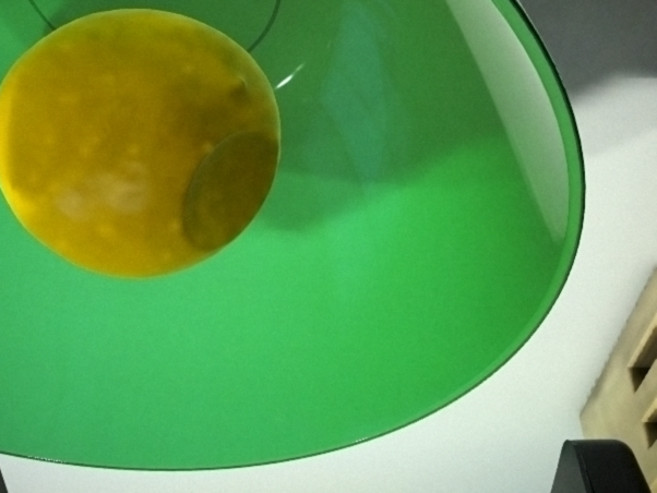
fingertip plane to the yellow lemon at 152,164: 59 mm
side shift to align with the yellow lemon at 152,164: left 26 mm
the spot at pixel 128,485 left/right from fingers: left 90 mm
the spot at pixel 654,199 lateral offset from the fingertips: right 103 mm
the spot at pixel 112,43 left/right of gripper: left
